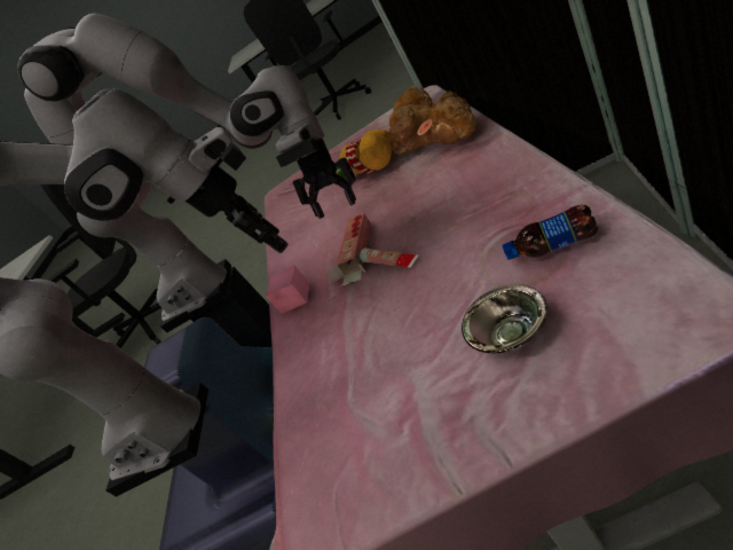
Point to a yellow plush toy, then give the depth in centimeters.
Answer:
(359,152), 143.8 centimeters

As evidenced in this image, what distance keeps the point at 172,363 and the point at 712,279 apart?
108.6 cm

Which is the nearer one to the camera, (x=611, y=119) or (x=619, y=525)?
(x=619, y=525)

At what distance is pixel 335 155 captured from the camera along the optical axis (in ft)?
5.62

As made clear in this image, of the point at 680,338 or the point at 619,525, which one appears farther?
the point at 619,525

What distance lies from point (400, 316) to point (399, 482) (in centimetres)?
32.3

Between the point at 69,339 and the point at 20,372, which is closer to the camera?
the point at 20,372

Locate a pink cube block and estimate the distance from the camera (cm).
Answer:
[288, 298], 114.3 cm

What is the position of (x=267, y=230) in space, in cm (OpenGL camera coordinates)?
(-15.5, 6.9, -79.9)

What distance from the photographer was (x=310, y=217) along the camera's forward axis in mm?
1465

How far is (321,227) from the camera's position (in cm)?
138.3

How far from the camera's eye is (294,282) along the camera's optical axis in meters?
1.14

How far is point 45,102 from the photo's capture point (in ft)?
3.54

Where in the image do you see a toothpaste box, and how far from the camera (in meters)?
(347, 250), 1.147 meters

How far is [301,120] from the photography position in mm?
1108

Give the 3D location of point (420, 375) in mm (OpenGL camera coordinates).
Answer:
(87, -161, -819)

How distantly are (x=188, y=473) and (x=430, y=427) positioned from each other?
1.06 meters

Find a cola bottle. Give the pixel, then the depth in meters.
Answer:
[559, 225], 0.819 meters

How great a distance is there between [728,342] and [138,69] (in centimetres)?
108.7

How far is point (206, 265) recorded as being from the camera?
1395 millimetres

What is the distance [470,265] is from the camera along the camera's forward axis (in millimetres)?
948

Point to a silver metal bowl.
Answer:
(503, 329)
